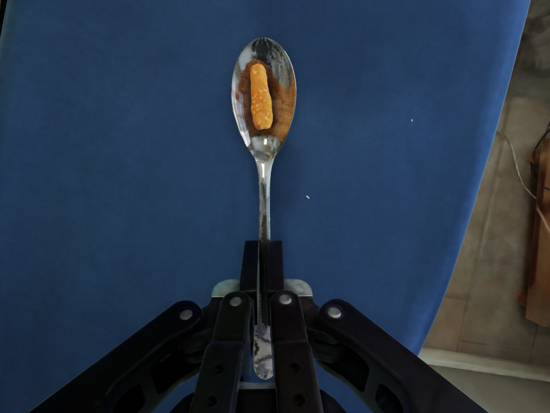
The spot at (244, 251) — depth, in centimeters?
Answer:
14.9cm
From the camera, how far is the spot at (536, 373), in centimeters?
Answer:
111.6cm
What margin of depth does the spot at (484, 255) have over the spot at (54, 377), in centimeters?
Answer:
95.6cm
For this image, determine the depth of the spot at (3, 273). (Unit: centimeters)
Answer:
20.8cm
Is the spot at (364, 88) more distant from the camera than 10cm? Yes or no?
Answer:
Yes
